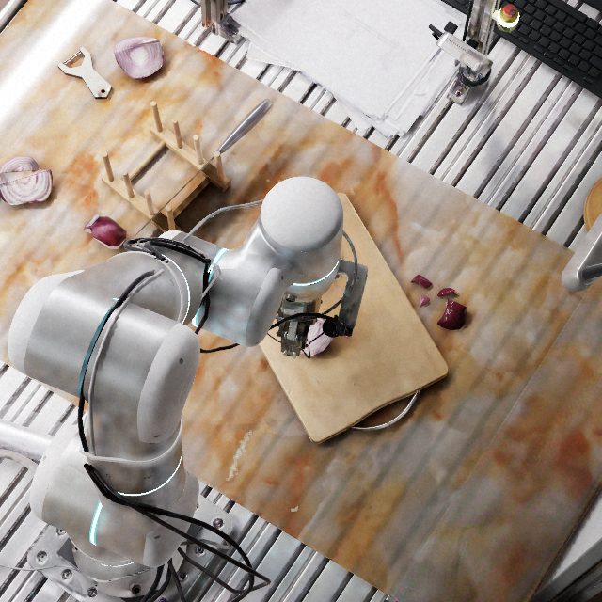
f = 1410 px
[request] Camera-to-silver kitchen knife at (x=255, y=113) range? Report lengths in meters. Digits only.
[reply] 2.15
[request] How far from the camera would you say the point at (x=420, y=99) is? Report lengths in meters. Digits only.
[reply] 2.26
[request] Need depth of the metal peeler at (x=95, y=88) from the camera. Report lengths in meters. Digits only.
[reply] 2.27
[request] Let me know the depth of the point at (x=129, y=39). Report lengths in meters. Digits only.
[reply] 2.29
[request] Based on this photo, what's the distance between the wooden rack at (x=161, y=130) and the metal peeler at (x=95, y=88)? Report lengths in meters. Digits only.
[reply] 0.14
